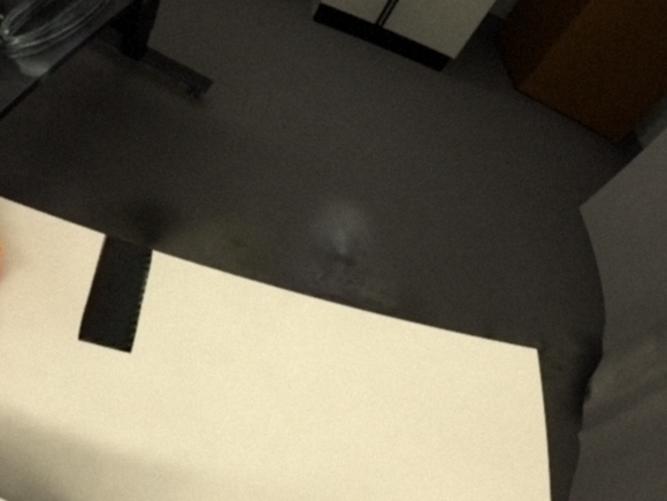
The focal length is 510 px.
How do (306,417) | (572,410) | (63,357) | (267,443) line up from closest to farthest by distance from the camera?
(63,357) < (267,443) < (306,417) < (572,410)

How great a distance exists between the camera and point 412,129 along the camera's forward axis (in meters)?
2.145

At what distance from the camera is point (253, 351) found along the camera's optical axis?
0.479 m

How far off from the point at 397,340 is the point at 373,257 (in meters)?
1.119

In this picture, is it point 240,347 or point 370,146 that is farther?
point 370,146

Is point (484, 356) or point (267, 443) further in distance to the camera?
point (484, 356)

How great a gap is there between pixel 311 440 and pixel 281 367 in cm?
7.6

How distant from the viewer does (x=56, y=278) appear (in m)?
0.418

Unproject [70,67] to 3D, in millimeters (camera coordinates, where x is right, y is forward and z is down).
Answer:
(-890, 1483, -608)

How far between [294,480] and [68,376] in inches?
8.61

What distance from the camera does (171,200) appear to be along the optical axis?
1.430 meters

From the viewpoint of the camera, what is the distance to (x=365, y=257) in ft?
5.453

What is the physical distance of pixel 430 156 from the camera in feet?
6.907

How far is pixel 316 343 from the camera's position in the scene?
0.515m

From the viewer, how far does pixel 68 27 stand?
489 mm

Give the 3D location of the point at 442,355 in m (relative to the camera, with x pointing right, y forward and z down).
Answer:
(0.128, 0.581, 0.123)

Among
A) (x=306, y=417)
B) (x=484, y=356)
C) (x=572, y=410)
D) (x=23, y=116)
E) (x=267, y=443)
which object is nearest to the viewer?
(x=267, y=443)

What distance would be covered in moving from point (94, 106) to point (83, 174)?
28.1cm

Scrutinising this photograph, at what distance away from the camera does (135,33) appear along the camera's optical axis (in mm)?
662

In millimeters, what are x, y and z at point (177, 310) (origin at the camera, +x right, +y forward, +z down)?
(-144, 462, 59)

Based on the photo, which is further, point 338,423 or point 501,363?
point 501,363

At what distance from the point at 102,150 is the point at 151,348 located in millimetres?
1166

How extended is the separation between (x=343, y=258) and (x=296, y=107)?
2.123 feet
